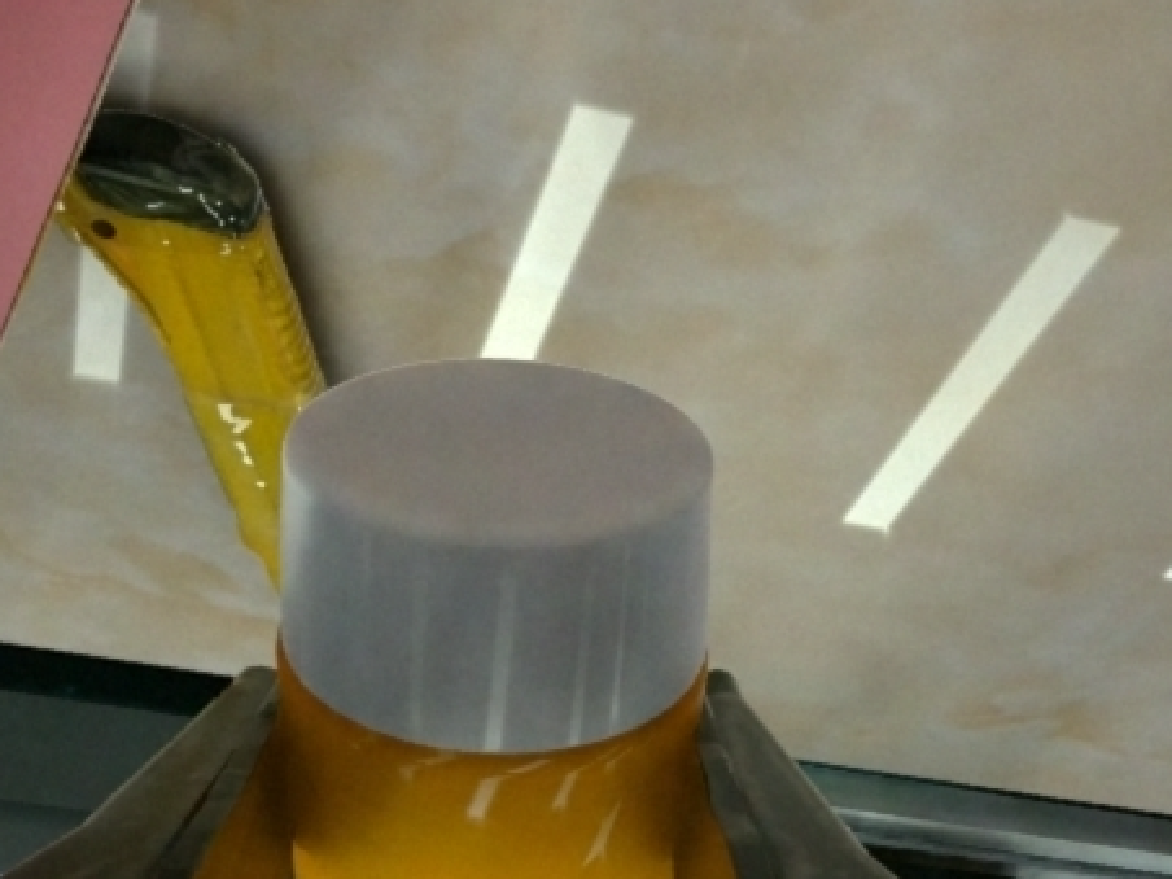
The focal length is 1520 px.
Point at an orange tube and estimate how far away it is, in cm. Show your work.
Pixel: (442, 499)
Endpoints: (280, 619), (707, 619)
Apparent size = 707 - 280 = 427 px
Actual size ≈ 3.1 cm
Depth = focal length * actual size / apparent size = 1520 * 3.1 / 427 = 11.0 cm
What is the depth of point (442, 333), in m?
0.265
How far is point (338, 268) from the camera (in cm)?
25.3
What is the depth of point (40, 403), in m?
0.281
